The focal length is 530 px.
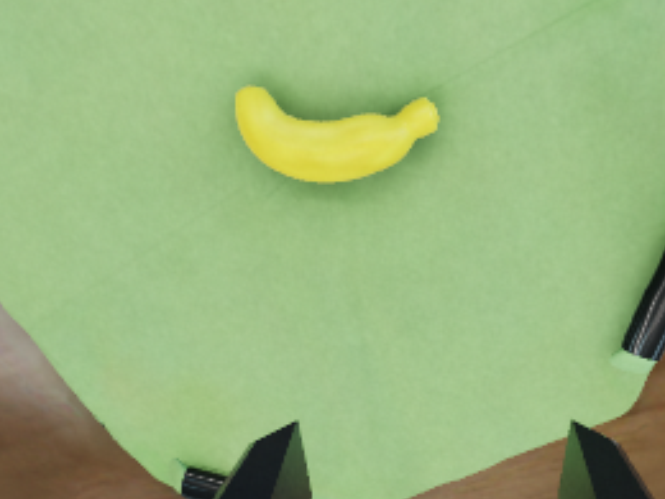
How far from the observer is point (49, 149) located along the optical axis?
0.792 ft

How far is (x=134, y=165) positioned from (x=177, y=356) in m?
0.087

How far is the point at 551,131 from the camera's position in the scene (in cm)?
18.0

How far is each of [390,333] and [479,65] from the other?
11.4 centimetres

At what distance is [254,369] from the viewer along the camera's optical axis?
251mm

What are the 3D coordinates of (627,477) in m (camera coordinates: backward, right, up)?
(-0.086, 0.053, -0.041)

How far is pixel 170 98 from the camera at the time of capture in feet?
0.719

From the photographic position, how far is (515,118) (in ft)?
0.599

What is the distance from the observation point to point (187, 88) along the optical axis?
216mm

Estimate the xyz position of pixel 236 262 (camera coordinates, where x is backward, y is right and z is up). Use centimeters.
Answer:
(-23.5, -3.7, -0.5)

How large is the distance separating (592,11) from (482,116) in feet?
0.163

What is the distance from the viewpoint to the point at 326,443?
25.5 centimetres

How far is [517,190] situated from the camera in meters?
0.190

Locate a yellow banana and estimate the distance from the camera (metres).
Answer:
[277,136], 0.191 metres
